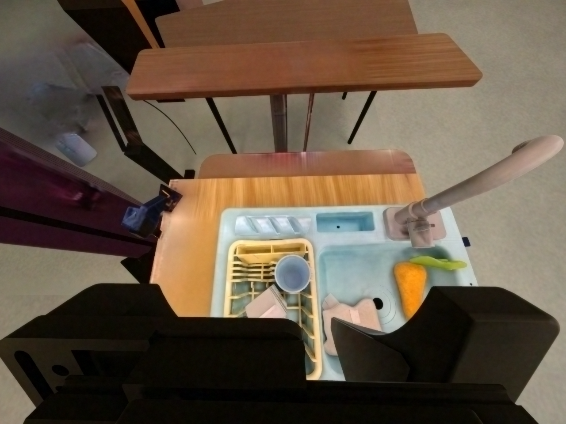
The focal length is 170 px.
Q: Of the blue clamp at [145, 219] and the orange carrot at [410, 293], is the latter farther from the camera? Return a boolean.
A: false
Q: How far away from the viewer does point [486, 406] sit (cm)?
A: about 2.9 centimetres
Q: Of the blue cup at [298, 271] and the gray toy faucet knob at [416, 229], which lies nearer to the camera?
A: the gray toy faucet knob
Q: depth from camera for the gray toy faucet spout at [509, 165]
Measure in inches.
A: about 5.7 inches
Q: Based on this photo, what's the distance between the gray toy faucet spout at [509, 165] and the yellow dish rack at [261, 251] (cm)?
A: about 30.3 centimetres
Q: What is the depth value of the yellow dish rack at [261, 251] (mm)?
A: about 314 millimetres
